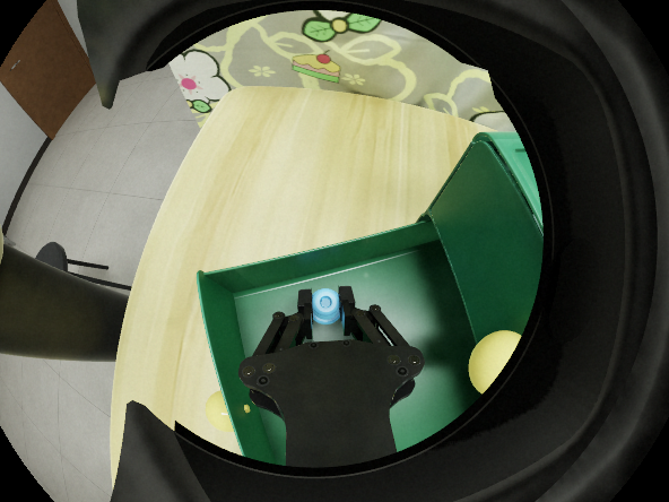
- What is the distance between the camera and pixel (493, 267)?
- 106 mm.
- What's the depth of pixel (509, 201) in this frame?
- 87 mm.
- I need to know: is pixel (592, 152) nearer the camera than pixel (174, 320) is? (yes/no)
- Yes.
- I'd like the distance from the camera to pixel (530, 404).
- 13 mm.
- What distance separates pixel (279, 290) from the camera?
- 211 mm.
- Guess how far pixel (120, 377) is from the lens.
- 241 mm.
